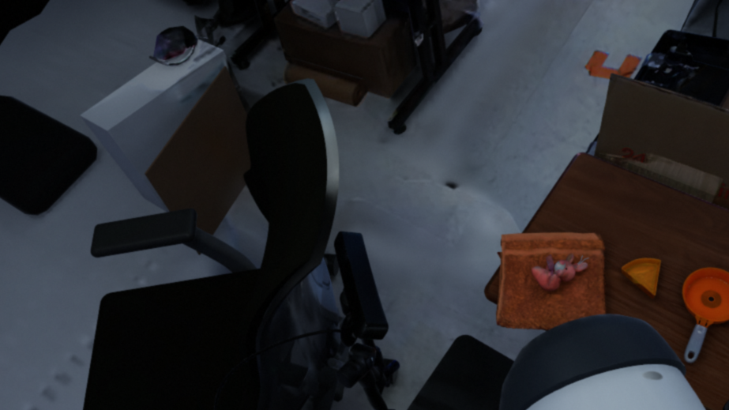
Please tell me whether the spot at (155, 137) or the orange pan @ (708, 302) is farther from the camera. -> the spot at (155, 137)
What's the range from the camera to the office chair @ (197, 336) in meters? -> 1.63 m
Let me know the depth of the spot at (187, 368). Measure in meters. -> 1.59 m
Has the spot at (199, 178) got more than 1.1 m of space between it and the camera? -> yes
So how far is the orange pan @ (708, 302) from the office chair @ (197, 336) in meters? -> 1.04 m
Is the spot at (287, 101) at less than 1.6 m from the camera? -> yes
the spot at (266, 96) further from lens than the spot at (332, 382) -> no
